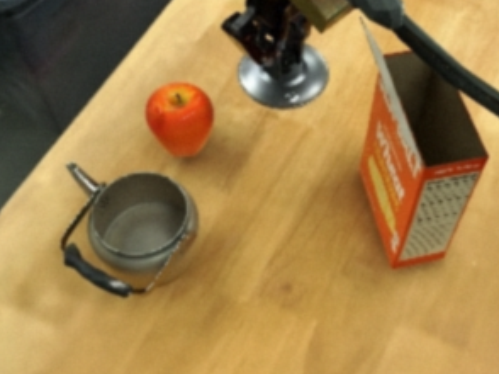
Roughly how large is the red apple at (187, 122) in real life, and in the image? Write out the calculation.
Real size ≈ 7.9 cm
Opposite edges: (154, 90), (205, 140)
Apparent size = √((205 - 154)² + (140 - 90)²) = 71 px
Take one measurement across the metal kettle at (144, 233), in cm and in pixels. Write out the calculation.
Real size ≈ 13.3 cm
Opposite edges: (68, 228), (199, 237)
Apparent size = √((199 - 68)² + (237 - 228)²) = 131 px
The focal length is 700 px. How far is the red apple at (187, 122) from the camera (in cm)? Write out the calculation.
Depth = focal length × real size / apparent size = 700 × 7.9 / 71 = 77.9 cm
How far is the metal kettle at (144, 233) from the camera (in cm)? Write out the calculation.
Depth = focal length × real size / apparent size = 700 × 13.3 / 131 = 71.1 cm
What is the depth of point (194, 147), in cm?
79.9
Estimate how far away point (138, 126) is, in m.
0.852
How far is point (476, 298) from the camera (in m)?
0.748
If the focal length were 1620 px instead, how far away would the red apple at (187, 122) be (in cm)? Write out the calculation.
Depth = focal length × real size / apparent size = 1620 × 7.9 / 71 = 180.3 cm
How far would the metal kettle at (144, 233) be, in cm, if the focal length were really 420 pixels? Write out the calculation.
Depth = focal length × real size / apparent size = 420 × 13.3 / 131 = 42.6 cm
